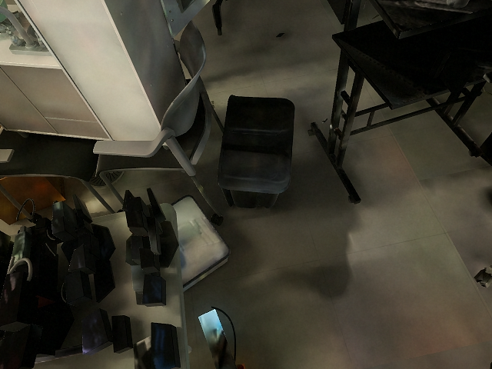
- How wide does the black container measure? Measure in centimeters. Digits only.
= 33
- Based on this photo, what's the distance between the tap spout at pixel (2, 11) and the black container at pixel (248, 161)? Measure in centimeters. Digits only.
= 98
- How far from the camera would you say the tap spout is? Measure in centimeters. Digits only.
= 95
